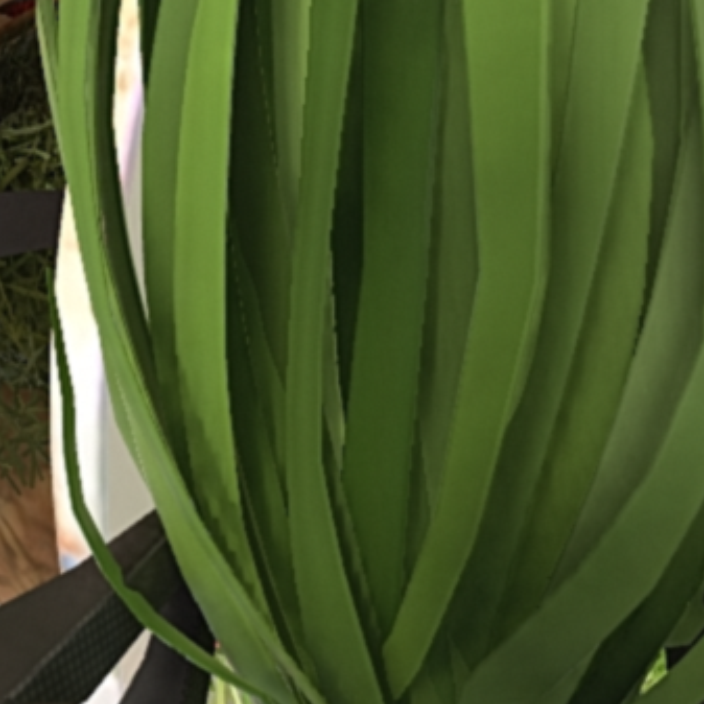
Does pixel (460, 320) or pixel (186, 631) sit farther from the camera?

pixel (186, 631)

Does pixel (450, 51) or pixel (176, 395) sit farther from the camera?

pixel (176, 395)

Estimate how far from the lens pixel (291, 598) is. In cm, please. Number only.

8.1

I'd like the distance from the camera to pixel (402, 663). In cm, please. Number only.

7.0

